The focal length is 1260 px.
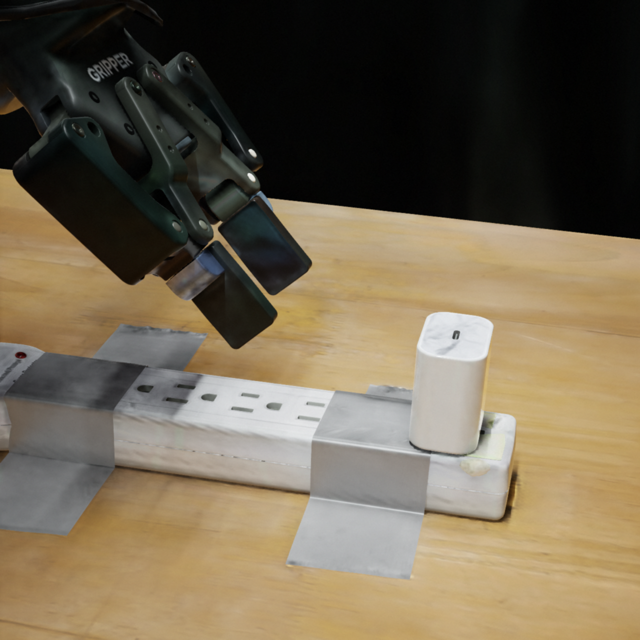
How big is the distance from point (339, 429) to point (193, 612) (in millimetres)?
102

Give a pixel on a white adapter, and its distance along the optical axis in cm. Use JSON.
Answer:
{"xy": [460, 368], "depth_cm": 47.3}

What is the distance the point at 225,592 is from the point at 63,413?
11.6 cm

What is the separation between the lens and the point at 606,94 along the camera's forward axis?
80.3 cm

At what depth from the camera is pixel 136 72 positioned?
0.489 m

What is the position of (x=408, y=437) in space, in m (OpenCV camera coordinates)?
(0.035, 0.047, 0.502)

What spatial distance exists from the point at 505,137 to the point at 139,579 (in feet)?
1.542

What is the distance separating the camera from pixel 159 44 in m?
0.862

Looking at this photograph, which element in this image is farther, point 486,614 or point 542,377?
point 542,377

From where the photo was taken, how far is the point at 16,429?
0.529 meters

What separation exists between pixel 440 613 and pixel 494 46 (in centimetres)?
46.2

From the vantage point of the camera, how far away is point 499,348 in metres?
0.643

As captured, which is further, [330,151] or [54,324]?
[330,151]

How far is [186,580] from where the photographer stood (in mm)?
457

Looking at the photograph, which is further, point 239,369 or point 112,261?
point 239,369

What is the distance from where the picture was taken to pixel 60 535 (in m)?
0.480

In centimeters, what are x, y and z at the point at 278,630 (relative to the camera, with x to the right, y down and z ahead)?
(-1.4, 10.7, 43.3)

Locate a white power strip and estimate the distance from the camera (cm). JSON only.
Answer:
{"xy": [197, 410], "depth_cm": 51.7}

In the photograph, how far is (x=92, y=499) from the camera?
0.503m
